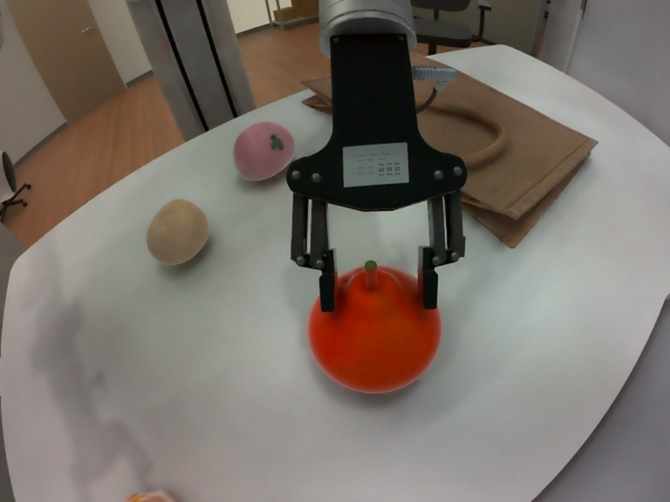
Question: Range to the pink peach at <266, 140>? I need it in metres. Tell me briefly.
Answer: Maybe 0.293 m.

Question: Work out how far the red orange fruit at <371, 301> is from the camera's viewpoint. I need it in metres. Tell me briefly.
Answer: The camera is 0.151 m from the red orange fruit at <371, 301>.

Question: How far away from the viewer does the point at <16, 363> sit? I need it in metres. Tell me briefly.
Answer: Close to 0.223 m.

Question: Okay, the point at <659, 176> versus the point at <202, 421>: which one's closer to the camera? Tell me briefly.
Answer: It's the point at <202, 421>.

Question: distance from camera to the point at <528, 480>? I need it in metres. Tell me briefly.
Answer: Close to 0.145 m.

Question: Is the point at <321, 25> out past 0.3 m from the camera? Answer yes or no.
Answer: no

